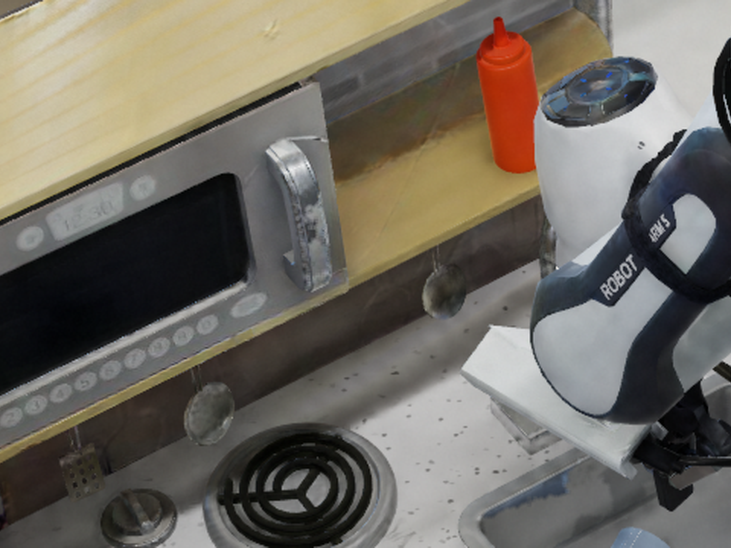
Operator: How far away does the microwave door at (210,238) sit from the point where this was shot?
A) 1.55 metres
B) 0.79 metres
Robot: A)
Operator: How far away does the surface at (460,121) sit from the point where this was shot?
A) 3.15 metres
B) 0.93 metres
C) 1.71 metres
Robot: C)
Operator: How far away does the stove knob at (134,506) sit from the point where this was shot?
A) 1.80 metres
B) 3.89 metres
C) 2.65 metres
Robot: A)
